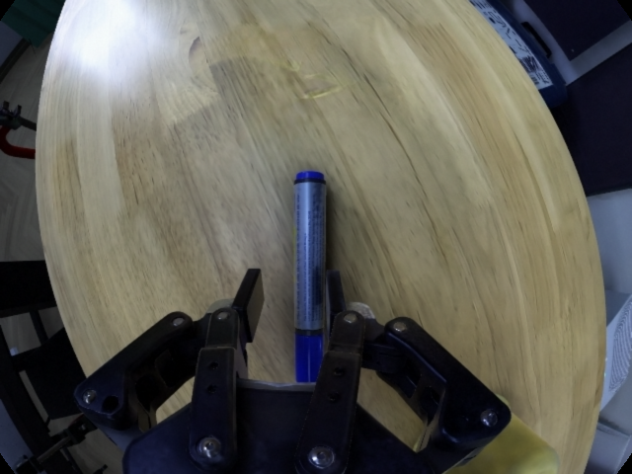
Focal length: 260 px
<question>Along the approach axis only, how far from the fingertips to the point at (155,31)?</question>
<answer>11.4 centimetres in the pointing direction.</answer>
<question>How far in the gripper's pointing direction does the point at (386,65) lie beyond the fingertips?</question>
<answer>That'd be 7.8 centimetres.</answer>
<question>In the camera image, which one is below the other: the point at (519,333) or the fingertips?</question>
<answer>The point at (519,333) appears below the fingertips in the camera image.</answer>
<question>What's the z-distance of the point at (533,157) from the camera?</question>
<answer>15.9 centimetres or so.</answer>
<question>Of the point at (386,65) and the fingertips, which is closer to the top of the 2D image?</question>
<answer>The point at (386,65) is closer to the top edge than the fingertips.</answer>
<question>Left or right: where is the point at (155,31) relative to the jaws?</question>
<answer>My answer: left.</answer>
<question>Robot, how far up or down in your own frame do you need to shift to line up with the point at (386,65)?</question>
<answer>Should be 13.5 centimetres up.</answer>
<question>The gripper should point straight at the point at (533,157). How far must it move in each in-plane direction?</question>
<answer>Move the gripper 19.2 centimetres to the right and 7.9 centimetres up.</answer>
